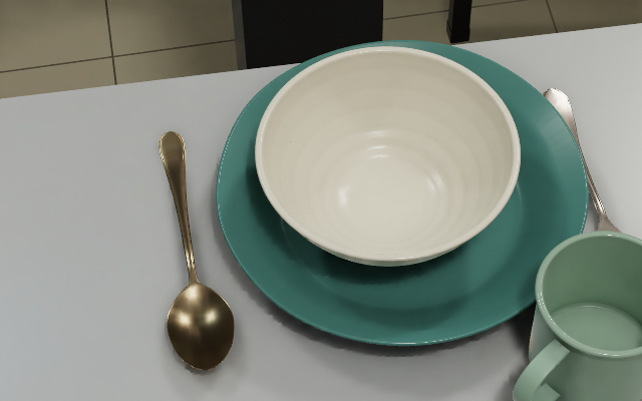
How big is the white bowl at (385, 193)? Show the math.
Actual span: about 15.9 cm
Edge pixels: (304, 70), (471, 237)
Apparent span = sqrt((471 - 304)^2 + (237 - 70)^2) = 236 px
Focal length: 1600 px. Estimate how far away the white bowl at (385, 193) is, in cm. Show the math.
Distance from the camera = focal length * actual span / apparent span = 1600 * 15.9 / 236 = 107.8 cm
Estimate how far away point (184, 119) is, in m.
1.135
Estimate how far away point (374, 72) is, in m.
1.078
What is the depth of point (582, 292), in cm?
102.7
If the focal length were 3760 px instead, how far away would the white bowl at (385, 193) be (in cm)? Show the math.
Distance from the camera = focal length * actual span / apparent span = 3760 * 15.9 / 236 = 253.3 cm
